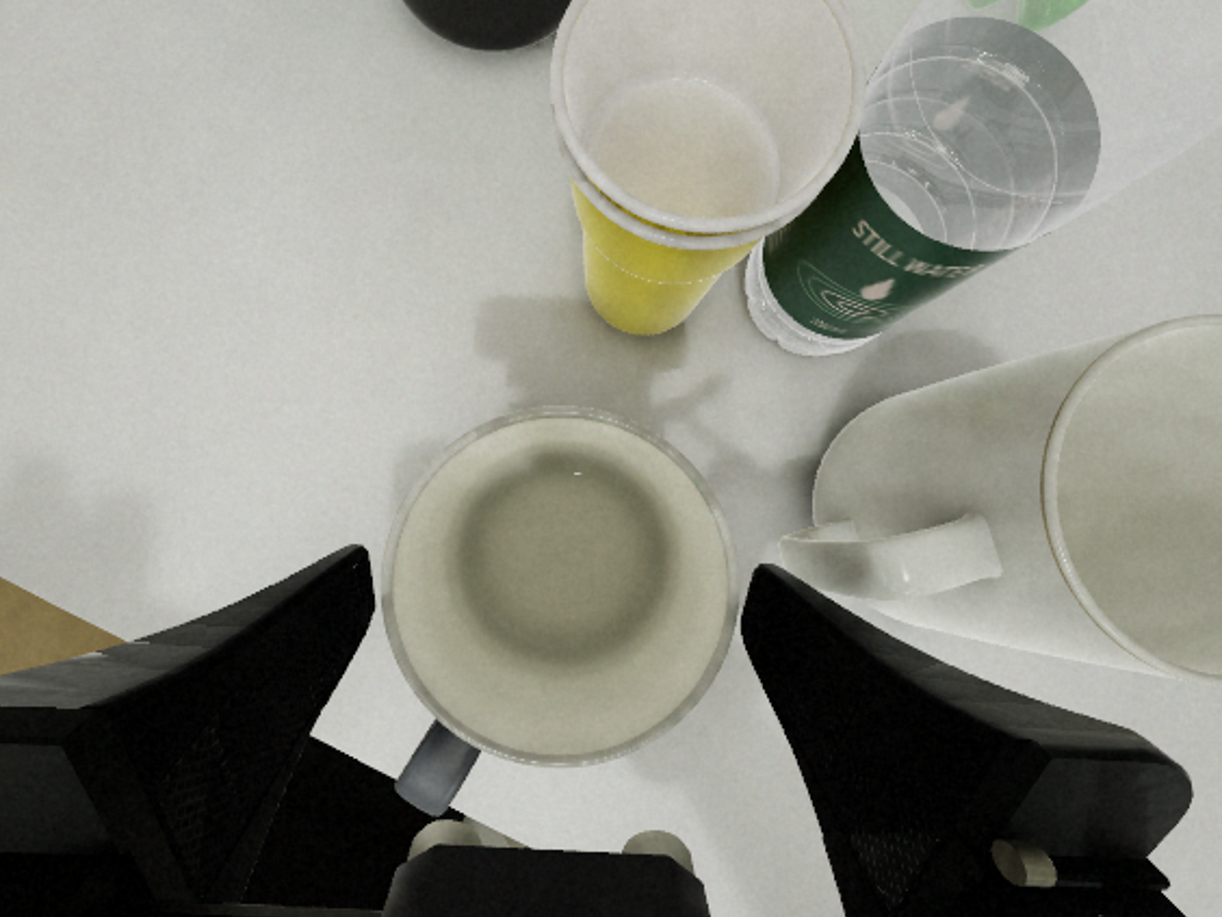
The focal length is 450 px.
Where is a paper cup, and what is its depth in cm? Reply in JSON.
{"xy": [731, 98], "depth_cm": 13.5}
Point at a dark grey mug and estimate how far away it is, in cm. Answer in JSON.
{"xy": [547, 566], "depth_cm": 18.1}
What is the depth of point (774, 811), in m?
0.183
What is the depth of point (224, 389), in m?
0.188
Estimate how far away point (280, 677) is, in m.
0.083
